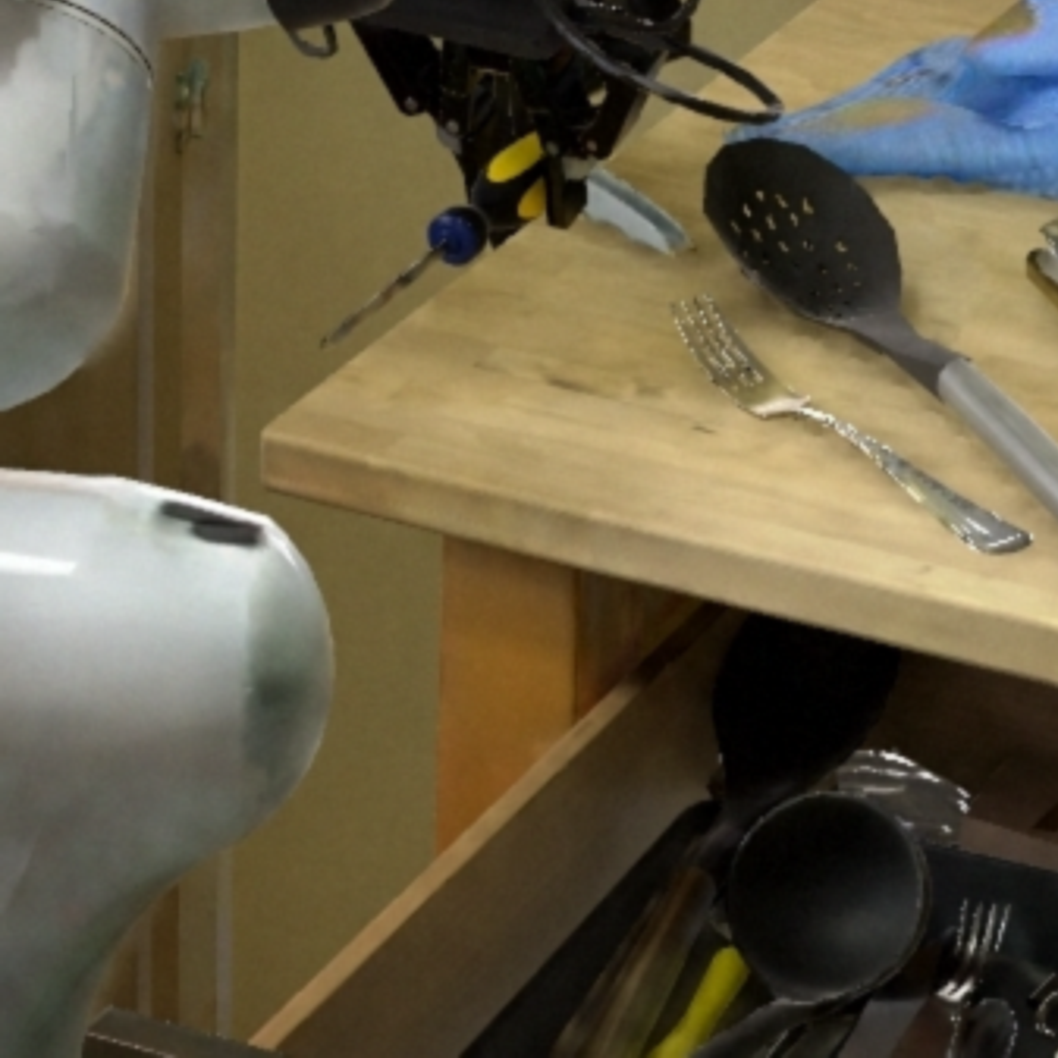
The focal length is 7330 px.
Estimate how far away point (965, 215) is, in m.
3.099
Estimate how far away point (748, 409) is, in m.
2.907
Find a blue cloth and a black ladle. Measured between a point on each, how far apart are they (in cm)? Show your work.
Blue cloth: pixel (1050, 89), depth ≈ 316.6 cm
Black ladle: pixel (814, 946), depth ≈ 286.1 cm
Gap in the image plane ≈ 35.7 cm
Depth gap = 316.6 − 286.1 = 30.5 cm
Distance = √(gap in the image plane² + depth gap²) = √(35.7² + 30.5²) = 47.0 cm
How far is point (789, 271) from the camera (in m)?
3.017
